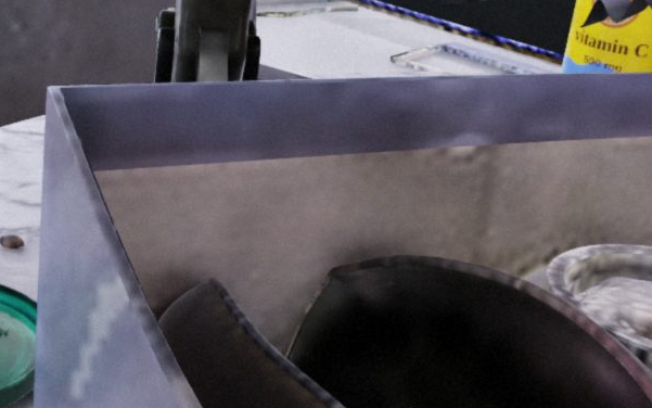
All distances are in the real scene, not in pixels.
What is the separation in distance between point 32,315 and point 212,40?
0.412 ft

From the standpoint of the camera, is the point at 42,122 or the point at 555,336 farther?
the point at 42,122

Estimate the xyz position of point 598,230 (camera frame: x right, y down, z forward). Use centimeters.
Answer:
(9.8, 1.0, 37.6)

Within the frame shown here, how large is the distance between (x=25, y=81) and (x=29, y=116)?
1.51 inches

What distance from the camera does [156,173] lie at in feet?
0.932

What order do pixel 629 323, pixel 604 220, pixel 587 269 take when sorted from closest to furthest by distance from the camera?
pixel 629 323, pixel 587 269, pixel 604 220

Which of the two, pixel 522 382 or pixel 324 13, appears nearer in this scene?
pixel 522 382

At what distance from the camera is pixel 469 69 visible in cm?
140.2

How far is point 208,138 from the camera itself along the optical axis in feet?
0.943

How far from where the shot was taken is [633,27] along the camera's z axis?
711 mm

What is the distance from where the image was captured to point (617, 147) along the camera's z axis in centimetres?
36.6

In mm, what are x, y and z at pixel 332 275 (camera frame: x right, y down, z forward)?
(2, 22, 324)

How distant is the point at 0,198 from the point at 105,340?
0.308 metres

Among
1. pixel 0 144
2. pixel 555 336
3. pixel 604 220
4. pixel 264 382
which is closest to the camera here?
pixel 264 382

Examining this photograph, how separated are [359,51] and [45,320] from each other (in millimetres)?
1178

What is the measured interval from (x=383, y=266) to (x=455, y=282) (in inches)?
0.86

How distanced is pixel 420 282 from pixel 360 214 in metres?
0.028

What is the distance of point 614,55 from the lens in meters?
0.720

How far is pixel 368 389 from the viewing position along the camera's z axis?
32.6 centimetres

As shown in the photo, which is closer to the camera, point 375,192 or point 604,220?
point 375,192

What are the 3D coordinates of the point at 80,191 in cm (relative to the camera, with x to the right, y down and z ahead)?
(-4.9, -0.3, 21.1)

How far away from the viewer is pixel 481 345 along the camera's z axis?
11.99 inches

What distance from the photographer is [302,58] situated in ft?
4.427
